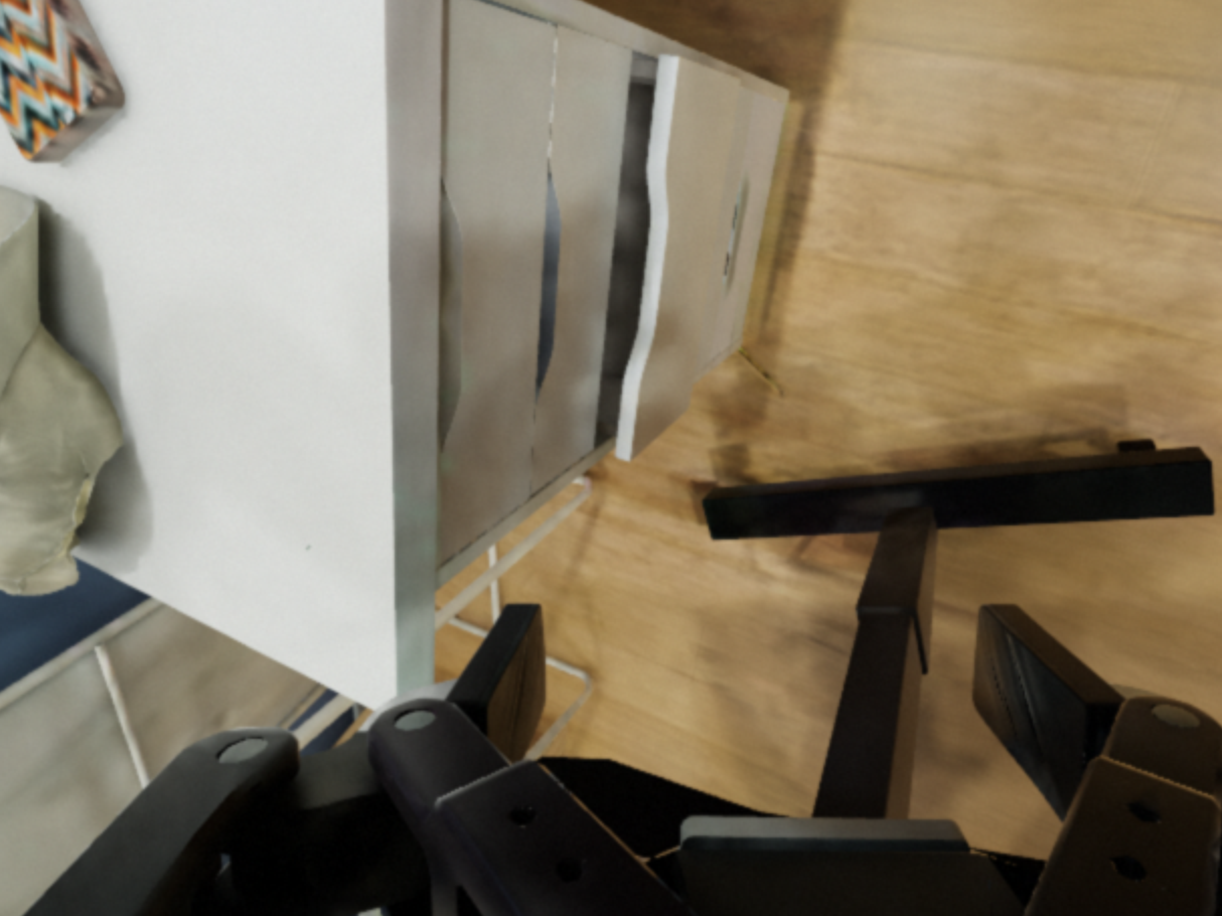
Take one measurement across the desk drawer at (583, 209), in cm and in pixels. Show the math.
Real span ~ 32.2 cm
Edges: (570, 466), (593, 36)
Span in pixels = sqrt((593 - 570)**2 + (466 - 36)**2) = 431 px
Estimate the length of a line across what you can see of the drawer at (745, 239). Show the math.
Real span ~ 32.6 cm
Edges: (727, 348), (770, 99)
Span in pixels = sqrt((770 - 727)**2 + (348 - 99)**2) = 253 px
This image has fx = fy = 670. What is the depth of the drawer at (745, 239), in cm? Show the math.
Distance from the camera = focal length * real span / span in pixels = 670 * 32.6 / 253 = 86.3 cm
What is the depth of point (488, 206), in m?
0.385
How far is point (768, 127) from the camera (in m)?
0.854
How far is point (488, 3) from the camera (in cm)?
35.2
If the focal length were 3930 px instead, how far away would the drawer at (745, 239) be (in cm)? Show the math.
Distance from the camera = focal length * real span / span in pixels = 3930 * 32.6 / 253 = 506.4 cm
